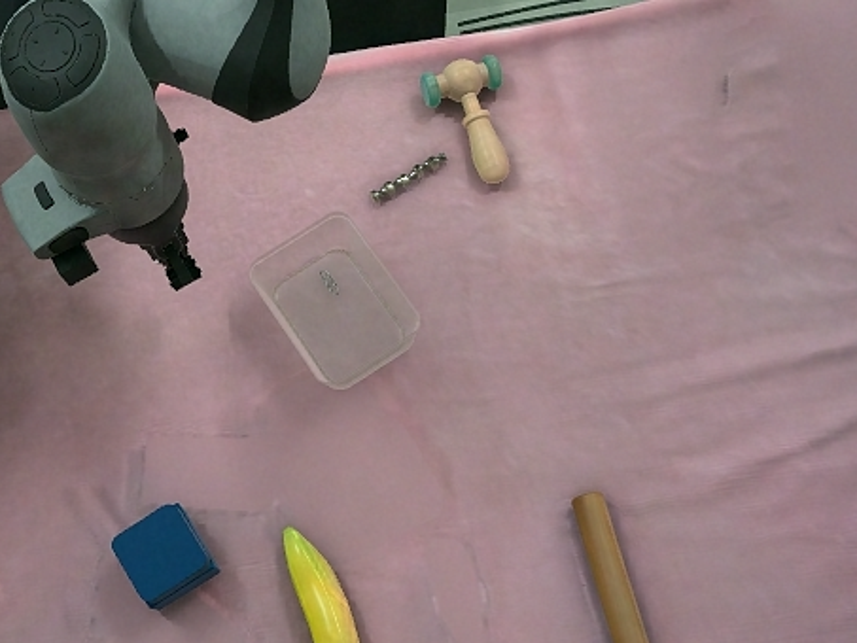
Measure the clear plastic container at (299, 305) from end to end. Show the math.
Real size: about 14.4 cm
Endpoints: (293, 235), (381, 366)
Size in the image = sqrt((381 - 293)^2 + (366 - 235)^2) = 158 px
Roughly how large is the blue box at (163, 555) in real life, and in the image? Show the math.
Real size: about 7.5 cm
Endpoints: (141, 520), (187, 593)
Size in the image = sqrt((187 - 141)^2 + (593 - 520)^2) = 86 px
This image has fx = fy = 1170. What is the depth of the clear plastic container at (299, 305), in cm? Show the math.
Depth = focal length * real size / size in the image = 1170 * 14.4 / 158 = 106.6 cm
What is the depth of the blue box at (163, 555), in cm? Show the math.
Depth = focal length * real size / size in the image = 1170 * 7.5 / 86 = 102.0 cm
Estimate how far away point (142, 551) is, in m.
0.98
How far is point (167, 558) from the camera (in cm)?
98.0
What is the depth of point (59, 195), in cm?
83.1
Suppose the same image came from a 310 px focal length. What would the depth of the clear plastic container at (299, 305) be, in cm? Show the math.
Depth = focal length * real size / size in the image = 310 * 14.4 / 158 = 28.3 cm
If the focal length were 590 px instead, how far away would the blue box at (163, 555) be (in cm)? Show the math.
Depth = focal length * real size / size in the image = 590 * 7.5 / 86 = 51.5 cm
